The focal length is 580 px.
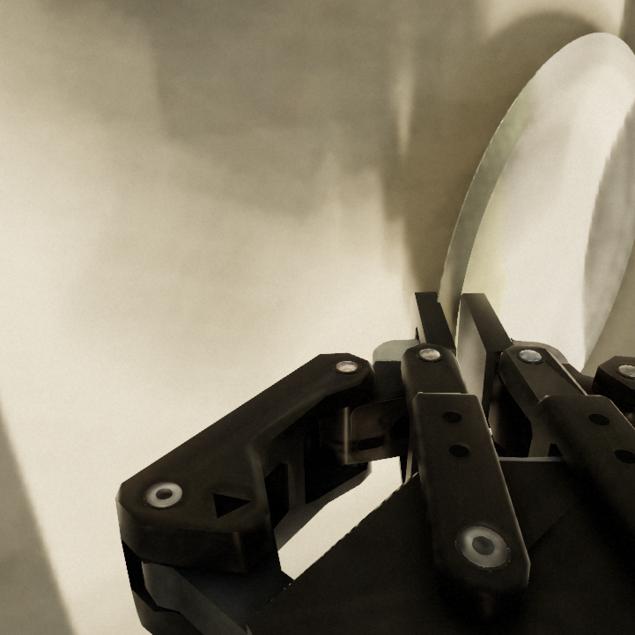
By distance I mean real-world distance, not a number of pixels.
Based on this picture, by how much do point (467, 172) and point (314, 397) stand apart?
0.13 metres

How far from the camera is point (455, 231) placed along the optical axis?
0.501 feet

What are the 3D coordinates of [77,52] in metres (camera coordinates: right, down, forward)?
(-0.057, -0.063, 0.137)

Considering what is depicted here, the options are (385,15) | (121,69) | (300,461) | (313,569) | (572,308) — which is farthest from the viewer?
(572,308)

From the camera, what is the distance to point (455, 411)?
0.317 ft

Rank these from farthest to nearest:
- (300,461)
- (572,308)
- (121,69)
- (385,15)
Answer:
(572,308), (385,15), (121,69), (300,461)

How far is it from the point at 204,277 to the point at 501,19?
5.08 inches

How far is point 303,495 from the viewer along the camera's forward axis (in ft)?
0.36

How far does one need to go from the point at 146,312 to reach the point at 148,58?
0.07 meters

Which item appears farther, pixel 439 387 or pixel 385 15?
pixel 385 15

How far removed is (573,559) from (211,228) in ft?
0.42

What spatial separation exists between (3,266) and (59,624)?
126 mm

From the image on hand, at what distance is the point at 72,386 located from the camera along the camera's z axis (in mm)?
166

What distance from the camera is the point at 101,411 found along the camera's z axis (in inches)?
6.80

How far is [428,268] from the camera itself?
0.21m

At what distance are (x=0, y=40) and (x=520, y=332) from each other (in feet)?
0.64

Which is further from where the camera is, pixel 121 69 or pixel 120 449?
pixel 120 449

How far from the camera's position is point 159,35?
0.14m

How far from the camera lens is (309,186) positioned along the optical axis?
0.587 ft

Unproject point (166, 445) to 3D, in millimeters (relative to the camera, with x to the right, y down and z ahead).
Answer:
(-49, 42, 188)

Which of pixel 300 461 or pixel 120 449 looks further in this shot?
pixel 120 449

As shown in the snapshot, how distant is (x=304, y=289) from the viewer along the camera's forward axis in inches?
7.55

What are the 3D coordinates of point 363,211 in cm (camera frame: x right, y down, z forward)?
(1.5, -3.5, 19.2)
